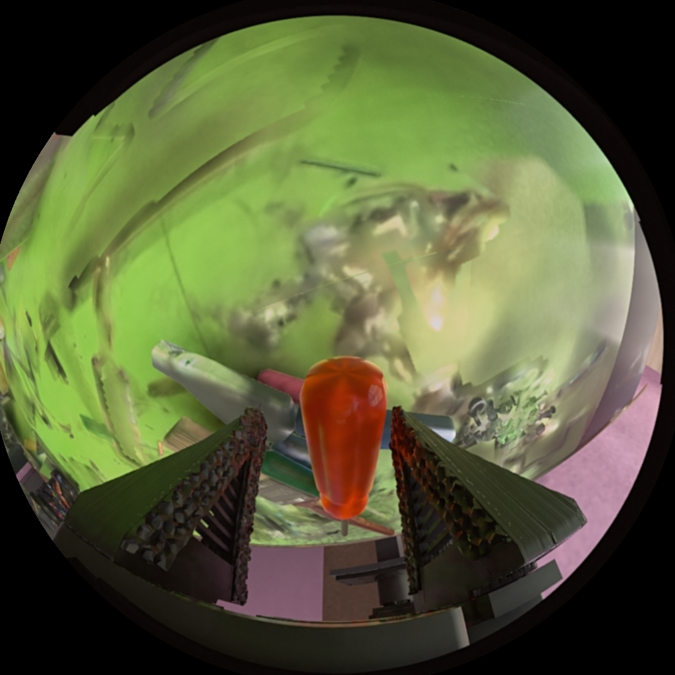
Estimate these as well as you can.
Distance from the jaw tips to the point at (x=351, y=89) along the approach axis?
A: 9 centimetres B: 14 centimetres C: 4 centimetres D: 6 centimetres
Answer:
D
To center the gripper on the point at (x=387, y=509), go left or right?
A: left B: right
Answer:
B
How much reach is still needed along the approach axis to get level with the point at (x=135, y=166)?
A: 1 centimetre B: 2 centimetres C: 4 centimetres D: 6 centimetres
Answer:
D
If the end effector travels 6 centimetres straight along where it's pointed, does it stop short of the point at (x=387, y=509)?
A: No B: Yes
Answer:
A
I need to line up with the point at (x=135, y=166). How far sideways?
A: right: 13 centimetres B: left: 13 centimetres
Answer:
B
do i go right to grab the point at (x=351, y=89)?
A: Yes B: No
Answer:
A
